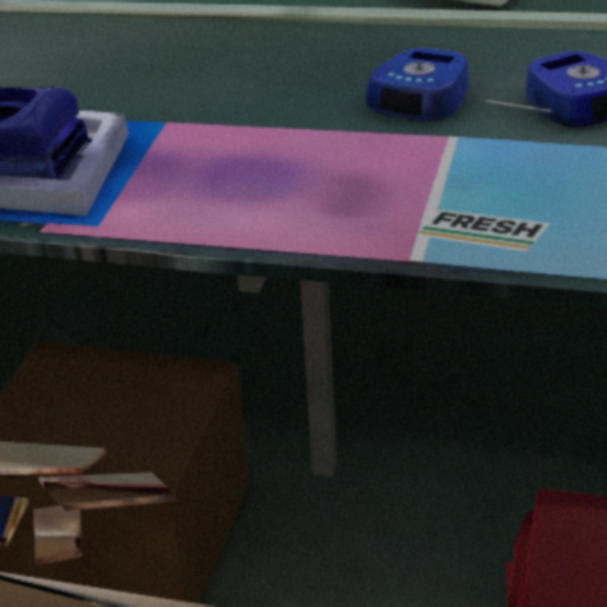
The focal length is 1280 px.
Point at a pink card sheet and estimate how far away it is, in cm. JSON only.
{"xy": [296, 198], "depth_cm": 186.0}
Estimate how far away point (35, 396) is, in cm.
226.8
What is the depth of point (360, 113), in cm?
213.4
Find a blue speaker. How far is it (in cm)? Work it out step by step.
Position in the image: (431, 85)
Edges: (368, 79), (467, 88)
Size in pixels = √((467 − 368)² + (88 − 79)²) = 99 px
True size ≈ 16.7 cm
Depth = focal length × true size ÷ size in pixels = 1280 × 16.7 ÷ 99 = 215.9 cm
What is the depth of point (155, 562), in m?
2.09
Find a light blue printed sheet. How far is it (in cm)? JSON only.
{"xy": [540, 194], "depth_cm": 180.4}
